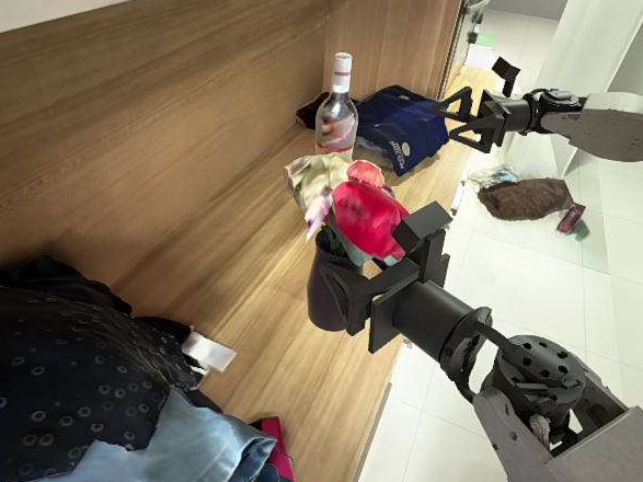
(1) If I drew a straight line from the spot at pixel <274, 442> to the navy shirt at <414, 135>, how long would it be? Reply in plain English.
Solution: The Euclidean distance from the spot at pixel <274, 442> to the navy shirt at <414, 135> measures 76.0 cm.
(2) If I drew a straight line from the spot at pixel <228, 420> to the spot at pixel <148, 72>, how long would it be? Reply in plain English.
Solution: The Euclidean distance from the spot at pixel <228, 420> to the spot at pixel <148, 72> measures 49.2 cm.
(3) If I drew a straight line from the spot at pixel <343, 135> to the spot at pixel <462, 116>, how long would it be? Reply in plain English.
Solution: The Euclidean distance from the spot at pixel <343, 135> to the spot at pixel <462, 116> measures 25.1 cm.
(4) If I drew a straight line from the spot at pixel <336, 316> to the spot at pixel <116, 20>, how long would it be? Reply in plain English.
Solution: The Euclidean distance from the spot at pixel <336, 316> to the spot at pixel <116, 20> measures 45.9 cm.
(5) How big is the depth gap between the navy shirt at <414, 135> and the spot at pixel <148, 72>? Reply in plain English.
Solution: The navy shirt at <414, 135> is farther from the camera than the spot at pixel <148, 72> by 35.8 cm.
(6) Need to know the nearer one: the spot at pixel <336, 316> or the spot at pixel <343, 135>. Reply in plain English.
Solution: Of the spot at pixel <336, 316> and the spot at pixel <343, 135>, the one in front from the camera's view is the spot at pixel <336, 316>.
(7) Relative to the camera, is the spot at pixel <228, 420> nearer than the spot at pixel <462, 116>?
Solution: Yep.
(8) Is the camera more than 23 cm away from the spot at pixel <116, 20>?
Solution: Yep.
